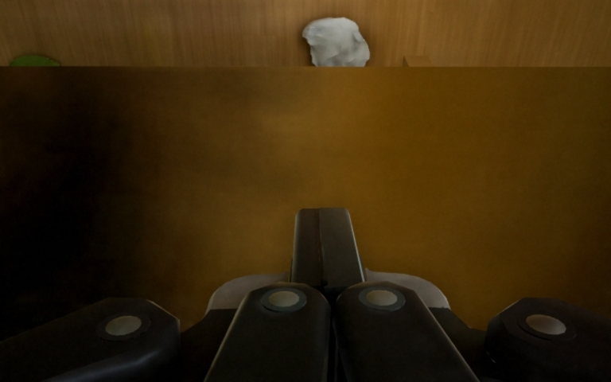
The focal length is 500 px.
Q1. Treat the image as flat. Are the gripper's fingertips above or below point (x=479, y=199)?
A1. Below.

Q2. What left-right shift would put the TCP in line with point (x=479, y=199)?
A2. Right by 46 mm.

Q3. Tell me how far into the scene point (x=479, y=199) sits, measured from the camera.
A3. 143 mm.

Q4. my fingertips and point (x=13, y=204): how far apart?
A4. 91 mm.

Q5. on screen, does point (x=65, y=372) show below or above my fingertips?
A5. Below.

